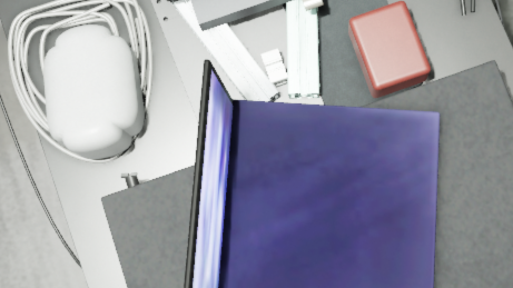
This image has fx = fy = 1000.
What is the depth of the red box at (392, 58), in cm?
124.1
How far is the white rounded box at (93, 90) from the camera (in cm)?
120.9
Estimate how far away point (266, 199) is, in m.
1.10
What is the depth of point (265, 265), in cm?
108.4
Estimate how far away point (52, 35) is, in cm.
129.0
